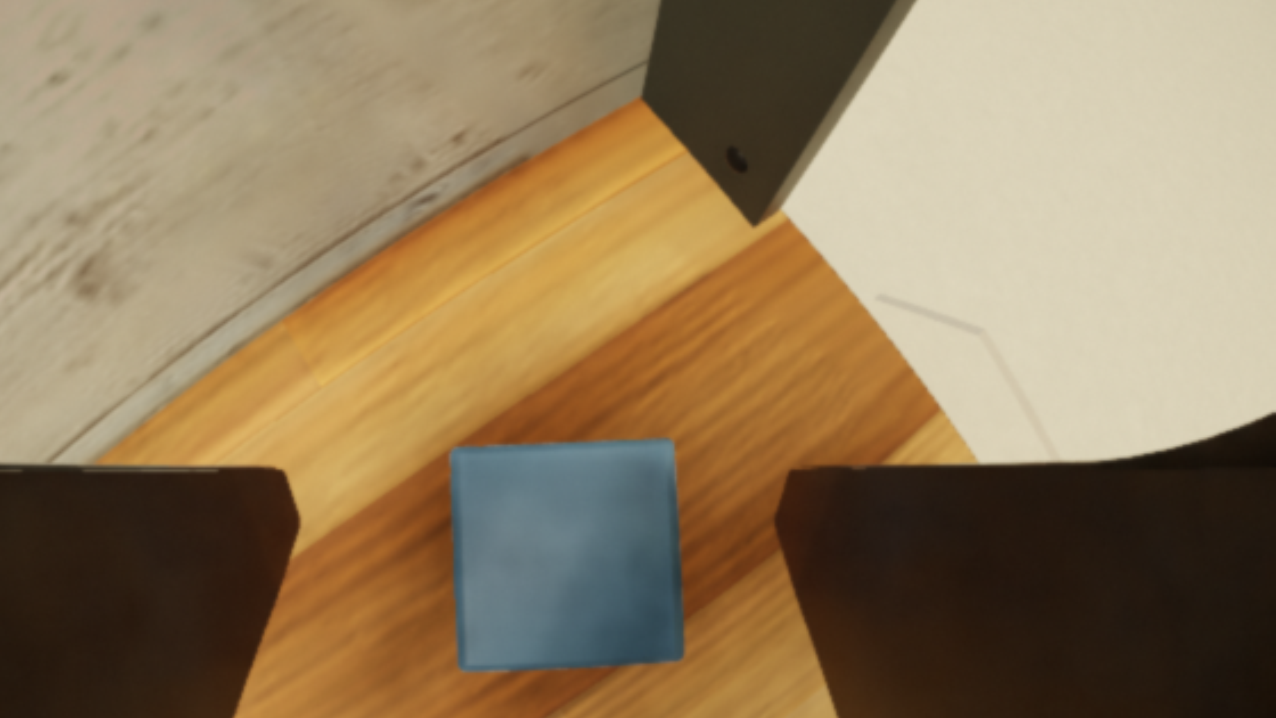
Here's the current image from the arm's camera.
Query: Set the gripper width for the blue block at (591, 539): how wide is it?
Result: 29 millimetres.
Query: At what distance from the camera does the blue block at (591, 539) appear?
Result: 88 millimetres.
